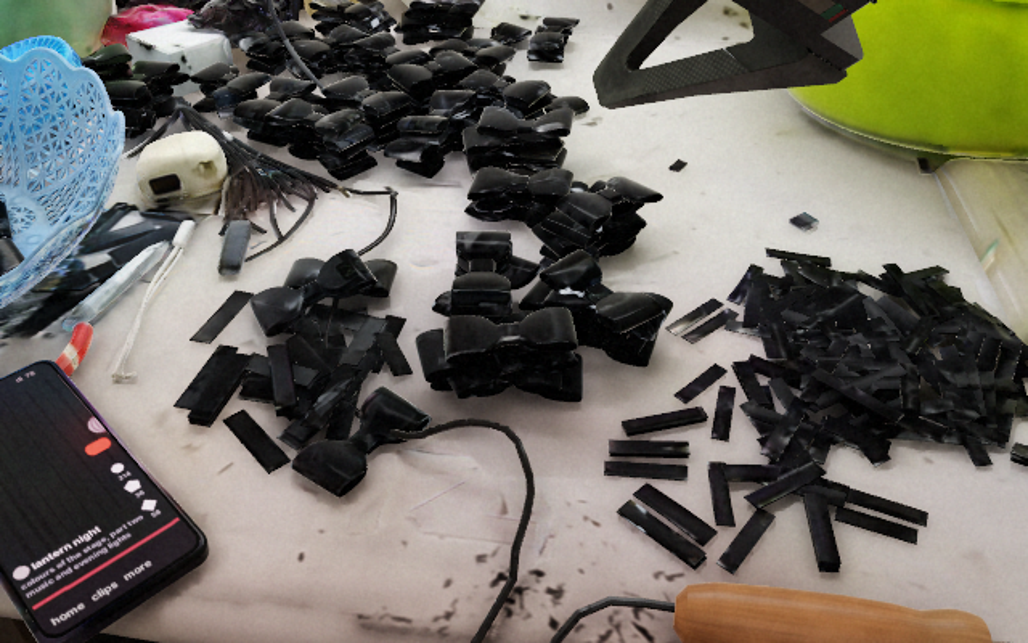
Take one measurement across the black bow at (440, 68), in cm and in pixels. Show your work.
Actual size: about 6.3 cm
Edges: (395, 81), (469, 60)
Size in the image = sqrt((469 - 395)^2 + (81 - 60)^2) = 77 px
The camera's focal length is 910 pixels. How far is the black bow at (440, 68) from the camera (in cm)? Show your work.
Distance = focal length * actual size / size in the image = 910 * 6.3 / 77 = 74.5 cm
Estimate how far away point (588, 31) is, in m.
0.857
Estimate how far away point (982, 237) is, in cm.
56.6
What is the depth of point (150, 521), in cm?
39.2
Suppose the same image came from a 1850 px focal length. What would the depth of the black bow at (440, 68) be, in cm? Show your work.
Distance = focal length * actual size / size in the image = 1850 * 6.3 / 77 = 151.4 cm
